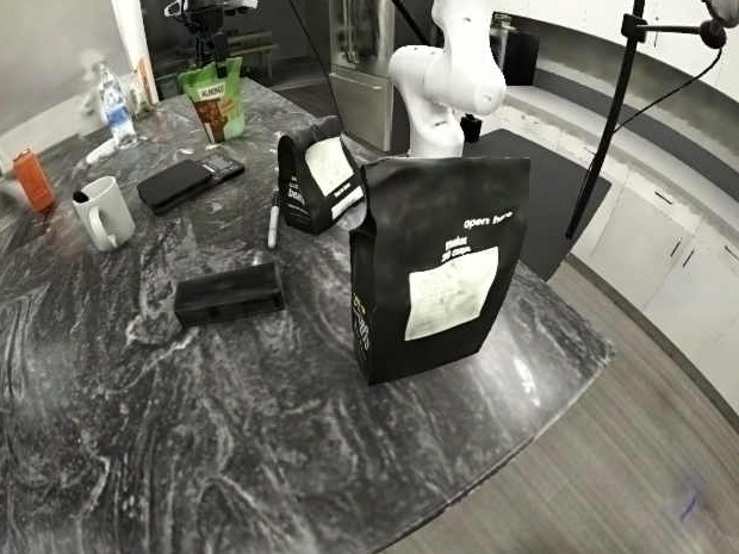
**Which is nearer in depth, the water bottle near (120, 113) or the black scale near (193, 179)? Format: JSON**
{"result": "black scale"}

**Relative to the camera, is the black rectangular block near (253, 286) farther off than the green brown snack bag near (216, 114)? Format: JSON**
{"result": false}

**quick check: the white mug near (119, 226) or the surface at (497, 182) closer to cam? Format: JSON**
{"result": "surface at (497, 182)"}

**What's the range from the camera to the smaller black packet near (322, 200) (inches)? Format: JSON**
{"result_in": 17.1}

